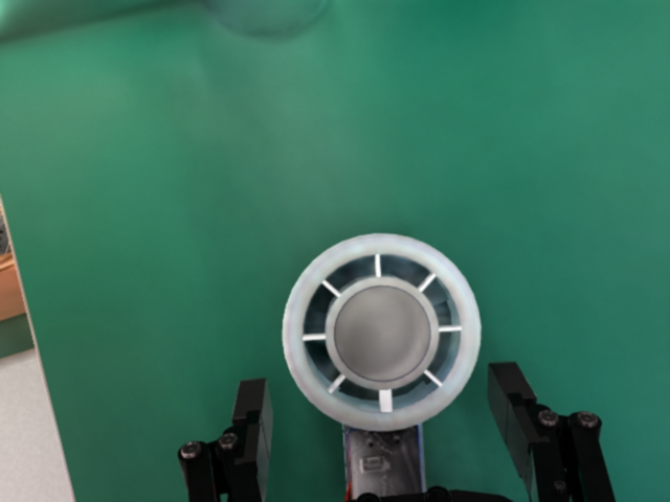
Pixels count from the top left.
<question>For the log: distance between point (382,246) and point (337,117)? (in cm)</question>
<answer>9.3 cm.</answer>
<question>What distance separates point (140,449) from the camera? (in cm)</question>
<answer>21.9 cm.</answer>
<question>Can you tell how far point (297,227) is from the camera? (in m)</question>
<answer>0.230 m.</answer>
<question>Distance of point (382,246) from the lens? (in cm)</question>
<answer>16.2 cm.</answer>
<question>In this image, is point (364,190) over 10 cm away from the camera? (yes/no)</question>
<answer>Yes.</answer>
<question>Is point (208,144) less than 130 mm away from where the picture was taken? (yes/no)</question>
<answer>No.</answer>
